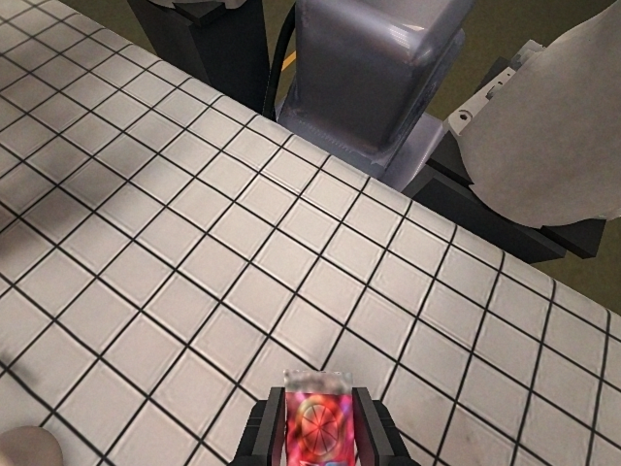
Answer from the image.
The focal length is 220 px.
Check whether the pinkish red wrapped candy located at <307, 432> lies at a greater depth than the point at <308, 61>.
nope
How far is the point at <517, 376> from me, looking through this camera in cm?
approximately 17 cm
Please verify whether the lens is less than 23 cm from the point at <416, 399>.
yep
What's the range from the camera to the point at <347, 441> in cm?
approximately 10 cm
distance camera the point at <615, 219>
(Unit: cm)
approximately 106 cm
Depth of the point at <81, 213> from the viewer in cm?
approximately 19 cm
